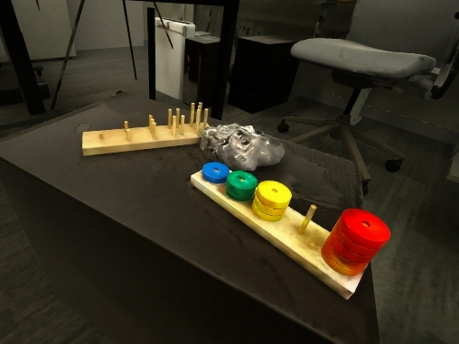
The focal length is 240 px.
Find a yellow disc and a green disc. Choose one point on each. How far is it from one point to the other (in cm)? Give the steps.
Yellow disc: pixel (266, 196), depth ≈ 25.3 cm
Green disc: pixel (238, 185), depth ≈ 28.0 cm
Difference in the image plane ≈ 2.7 cm
Depth difference = 28.0 - 25.3 = 2.7 cm
Straight-line distance = √(difference in the image plane² + depth difference²) = √(2.7² + 2.7²) = 3.8 cm
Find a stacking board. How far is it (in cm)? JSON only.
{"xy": [301, 232], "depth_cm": 25.2}
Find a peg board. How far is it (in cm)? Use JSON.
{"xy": [154, 135], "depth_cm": 38.9}
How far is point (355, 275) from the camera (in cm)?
21.8
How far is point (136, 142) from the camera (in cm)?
37.9
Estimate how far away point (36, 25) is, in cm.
219.0
